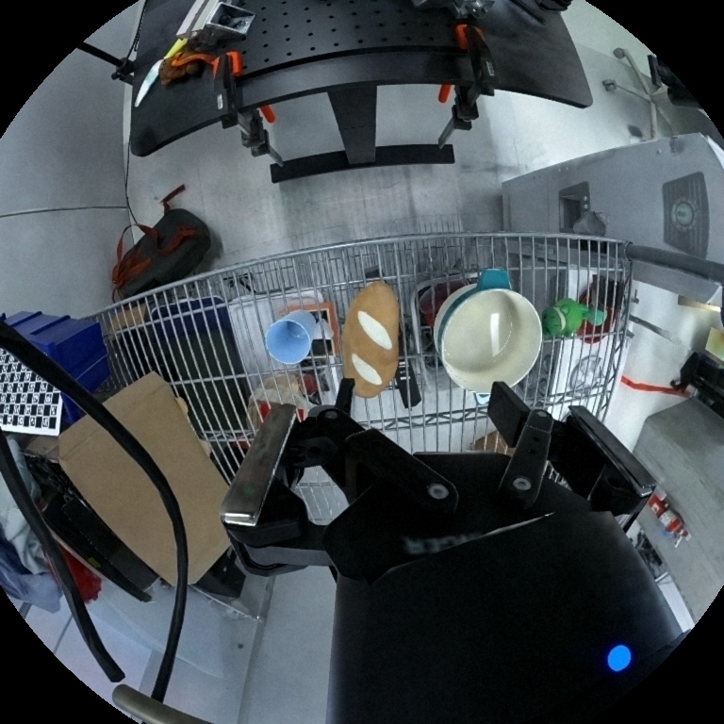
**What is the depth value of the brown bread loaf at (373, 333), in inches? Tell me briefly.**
Approximately 11.9 inches.

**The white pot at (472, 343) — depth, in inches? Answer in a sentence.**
I'd say 14.1 inches.

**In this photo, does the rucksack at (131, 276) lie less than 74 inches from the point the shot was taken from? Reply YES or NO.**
YES

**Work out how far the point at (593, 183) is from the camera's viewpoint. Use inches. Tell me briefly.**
15.4 inches or so.

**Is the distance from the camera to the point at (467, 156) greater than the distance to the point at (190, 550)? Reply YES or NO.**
YES

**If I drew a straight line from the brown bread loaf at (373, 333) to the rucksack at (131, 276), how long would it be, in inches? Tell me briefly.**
Around 38.7 inches, point to point.

